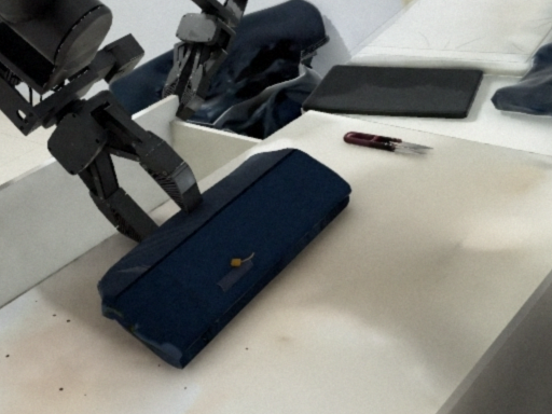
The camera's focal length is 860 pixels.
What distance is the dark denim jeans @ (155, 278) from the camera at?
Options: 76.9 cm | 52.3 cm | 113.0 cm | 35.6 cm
76.9 cm
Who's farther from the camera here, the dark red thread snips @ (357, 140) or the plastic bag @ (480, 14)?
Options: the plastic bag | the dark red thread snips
the plastic bag
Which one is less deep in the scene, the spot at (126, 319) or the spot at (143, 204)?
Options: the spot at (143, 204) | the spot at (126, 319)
the spot at (126, 319)
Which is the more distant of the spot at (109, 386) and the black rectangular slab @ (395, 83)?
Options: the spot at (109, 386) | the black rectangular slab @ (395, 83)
the black rectangular slab @ (395, 83)
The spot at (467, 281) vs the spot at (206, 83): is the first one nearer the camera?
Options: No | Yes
Yes
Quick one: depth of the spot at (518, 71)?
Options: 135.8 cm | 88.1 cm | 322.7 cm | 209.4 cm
135.8 cm
